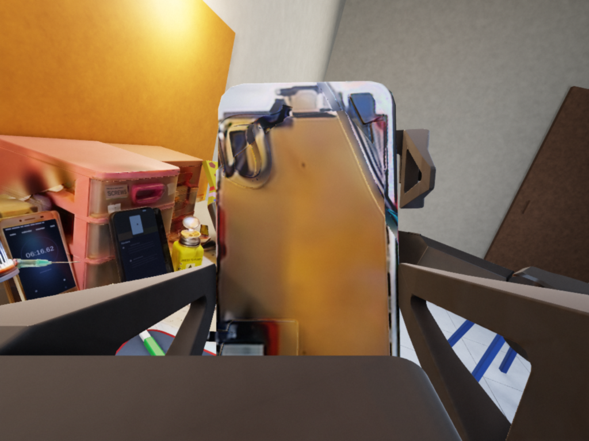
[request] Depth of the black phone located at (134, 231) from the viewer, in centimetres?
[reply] 43.9 centimetres, roughly.
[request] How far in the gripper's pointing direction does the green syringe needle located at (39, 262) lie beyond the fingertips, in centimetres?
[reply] 7.3 centimetres in the pointing direction.
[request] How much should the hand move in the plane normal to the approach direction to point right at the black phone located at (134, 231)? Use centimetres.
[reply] Move the gripper 26.1 centimetres to the left and 10.0 centimetres down.
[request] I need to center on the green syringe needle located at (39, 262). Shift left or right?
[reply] Going by the photo, left.
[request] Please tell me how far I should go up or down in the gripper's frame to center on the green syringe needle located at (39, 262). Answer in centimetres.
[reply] For the arm to point straight at the green syringe needle located at (39, 262), its up/down shift in the gripper's frame is 3.1 centimetres down.
